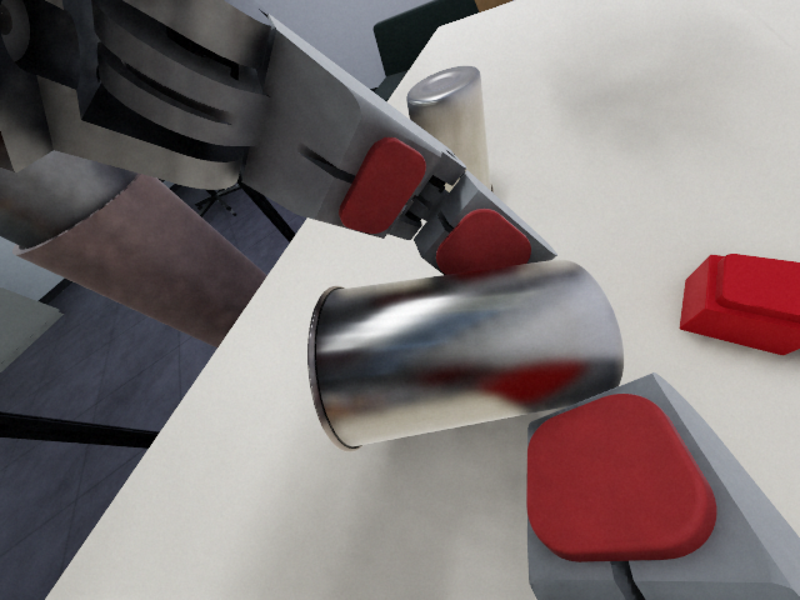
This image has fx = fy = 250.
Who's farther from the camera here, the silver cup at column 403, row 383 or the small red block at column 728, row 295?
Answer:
small red block
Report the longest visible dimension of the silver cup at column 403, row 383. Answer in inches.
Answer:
3.2
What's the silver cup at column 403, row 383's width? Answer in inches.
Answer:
1.8
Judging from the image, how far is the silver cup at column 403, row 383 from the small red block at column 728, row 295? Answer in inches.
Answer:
5.4
